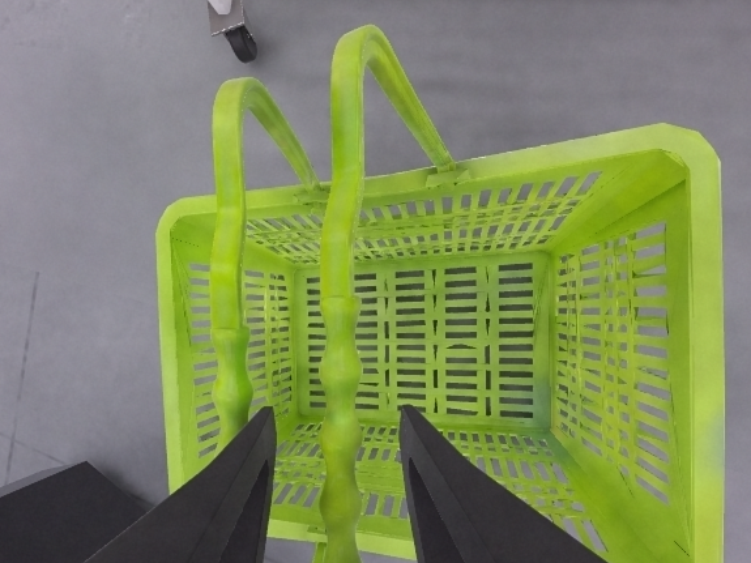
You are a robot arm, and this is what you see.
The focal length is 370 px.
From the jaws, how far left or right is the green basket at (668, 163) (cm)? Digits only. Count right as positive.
17.9
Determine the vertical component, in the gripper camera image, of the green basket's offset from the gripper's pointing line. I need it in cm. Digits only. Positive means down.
-5.6
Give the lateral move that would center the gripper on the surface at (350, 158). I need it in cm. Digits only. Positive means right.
0.4
